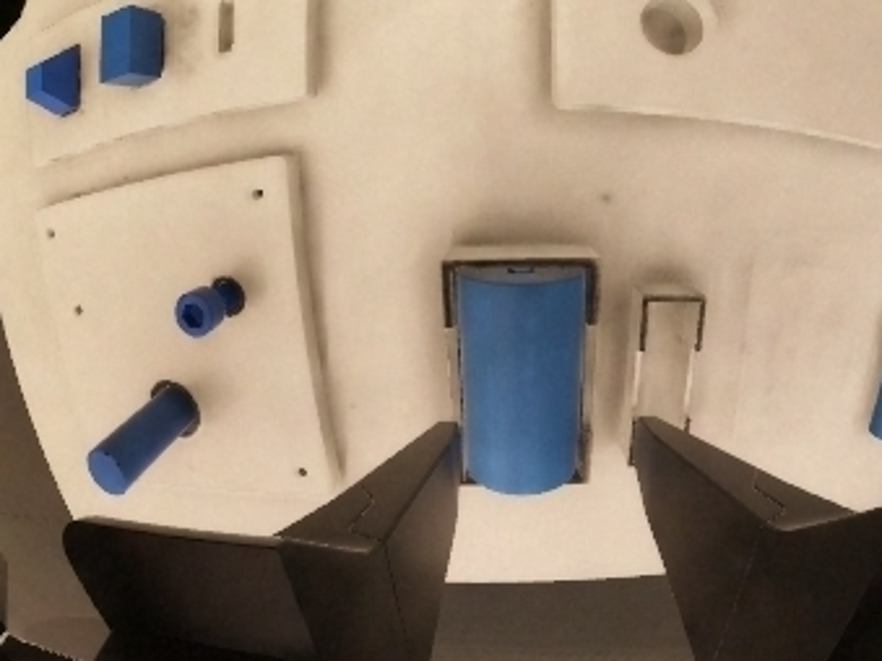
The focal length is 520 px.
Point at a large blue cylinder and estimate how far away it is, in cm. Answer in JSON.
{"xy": [534, 451], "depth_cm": 13.1}
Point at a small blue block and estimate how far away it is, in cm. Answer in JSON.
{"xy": [55, 79], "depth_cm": 9.6}
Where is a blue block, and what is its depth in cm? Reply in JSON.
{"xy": [136, 45], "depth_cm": 9.5}
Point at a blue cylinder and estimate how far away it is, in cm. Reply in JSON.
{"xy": [139, 448], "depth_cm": 12.2}
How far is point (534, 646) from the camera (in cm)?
21.8
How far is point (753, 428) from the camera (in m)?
0.167
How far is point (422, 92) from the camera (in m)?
0.125
